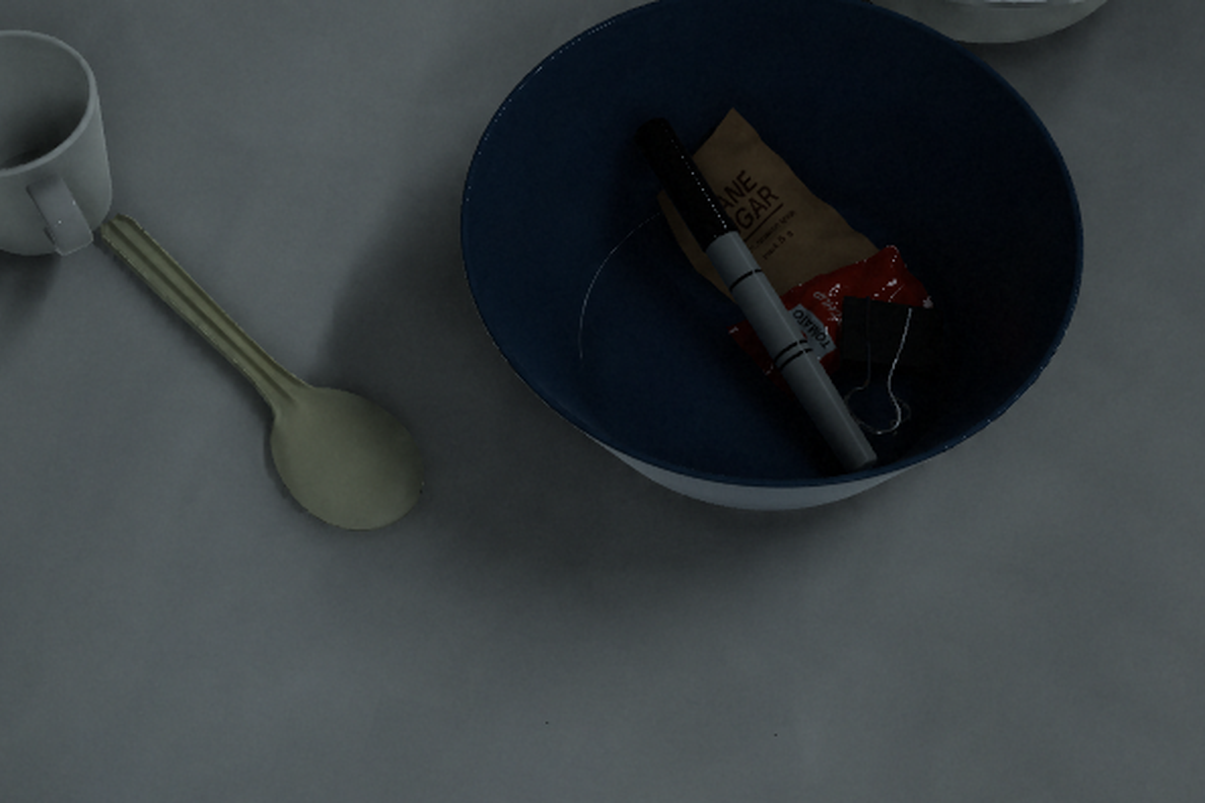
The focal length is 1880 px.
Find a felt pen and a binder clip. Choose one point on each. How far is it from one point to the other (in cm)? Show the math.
Felt pen: at (743, 272), depth ≈ 56.4 cm
Binder clip: at (917, 341), depth ≈ 57.7 cm
Offset in the image plane ≈ 5.7 cm
Depth offset = 57.7 − 56.4 = 1.3 cm
Distance = √(offset in the image plane² + depth offset²) = √(5.7² + 1.3²) = 5.8 cm
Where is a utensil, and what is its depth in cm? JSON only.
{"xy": [329, 459], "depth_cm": 54.9}
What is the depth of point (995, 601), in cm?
54.5
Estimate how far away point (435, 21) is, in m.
0.65
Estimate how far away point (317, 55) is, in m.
0.64
